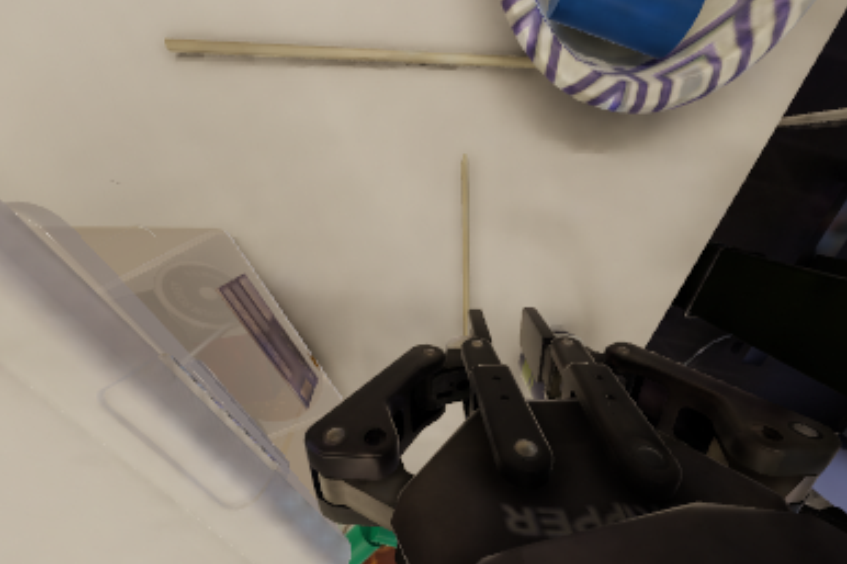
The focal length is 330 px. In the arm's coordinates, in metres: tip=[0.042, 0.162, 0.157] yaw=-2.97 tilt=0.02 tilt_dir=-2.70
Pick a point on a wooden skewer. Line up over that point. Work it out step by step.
Wooden skewer: at (268, 49)
Spot straight below the gripper: (482, 286)
Error right in the image ≈ -0.116 m
Error up in the image ≈ 0.130 m
Image right, in the arm's axes = (cos(yaw), sin(yaw)) = (cos(-2.97), sin(-2.97)) = (-0.985, -0.171)
Image up, in the arm's axes = (-sin(yaw), cos(yaw)) = (0.171, -0.985)
Move = error right × image right + error up × image up = -0.116 × (-0.985, -0.171) + 0.130 × (0.171, -0.985) = (0.136, -0.108) m
New position = tip + move = (0.042, 0.162) + (0.136, -0.108) = (0.178, 0.054) m
Length of the move = √(0.136² + (-0.108)²) = 0.174 m
Lined up before the move (within 0.02 m)? 0.174 ≥ 0.02, so no
